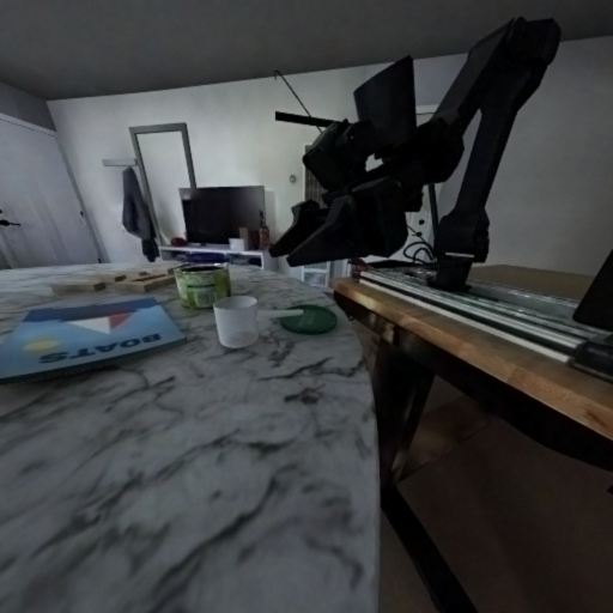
(1) In the actual world, the green can at x=208, y=290 is how far from the blue book at x=107, y=325, in mm?
Solution: Roughly 125 mm in a straight line.
(2) Relative to the camera, is the green can at x=208, y=290 nearer than the translucent white plastic scoop at x=235, y=321? Return a boolean.
Solution: false
(3) Estimate, in the real 3D scene, the distance from the wooden block at x=125, y=285 to the translucent white plastic scoop at x=235, y=321. Measure in mm.
Solution: Somewhere around 357 mm.
(4) quick check: the blue book at x=107, y=325 or the wooden block at x=125, y=285 closer to cam?
Solution: The blue book.
(5) How far apart are the surface at x=432, y=571 and the surface at x=442, y=290 in real space, point to point, in mm?
Solution: Roughly 679 mm in a straight line.
(6) I want the one farther from the camera, the surface at x=478, y=331 or the surface at x=338, y=473.
Solution: Farther: the surface at x=478, y=331
(7) Could you tell me how far apart the surface at x=61, y=513 and the surface at x=478, y=331 really are, in mm?
Solution: About 484 mm, straight-line.
